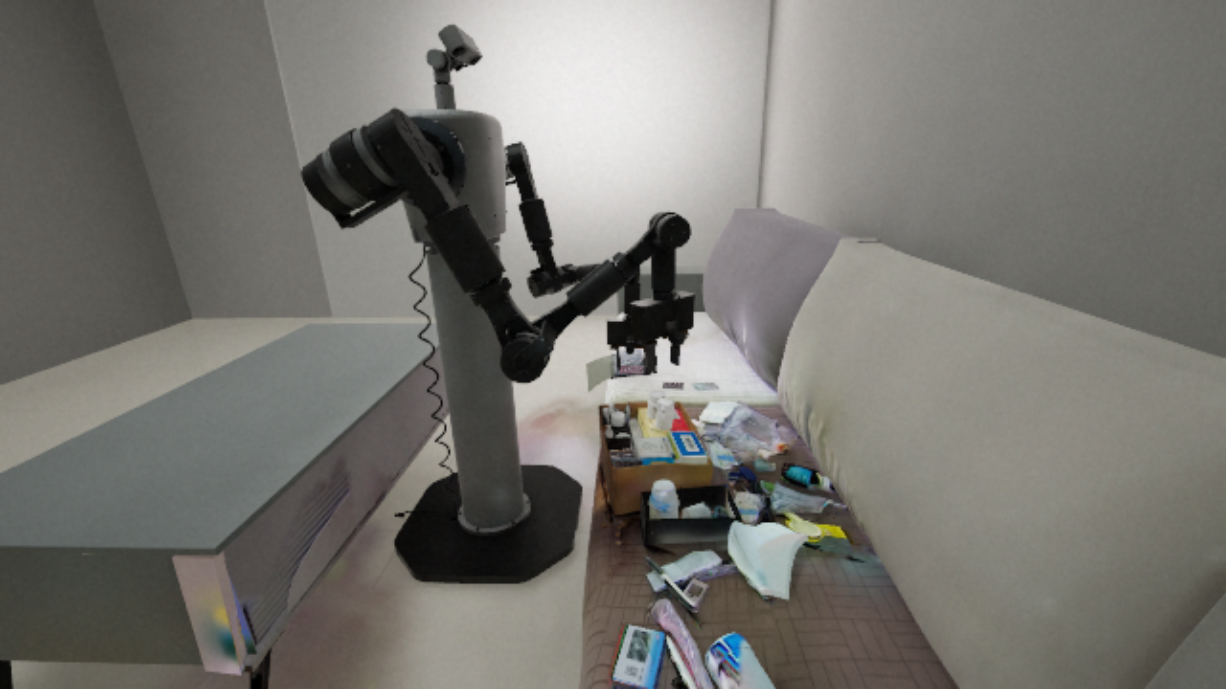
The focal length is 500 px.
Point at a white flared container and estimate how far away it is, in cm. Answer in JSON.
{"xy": [763, 554], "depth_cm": 83.8}
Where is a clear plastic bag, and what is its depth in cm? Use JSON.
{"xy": [749, 437], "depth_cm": 117.2}
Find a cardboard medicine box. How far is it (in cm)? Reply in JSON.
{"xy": [642, 475], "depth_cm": 95.8}
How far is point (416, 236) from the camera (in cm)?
116.2
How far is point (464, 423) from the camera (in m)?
1.333
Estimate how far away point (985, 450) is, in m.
0.600
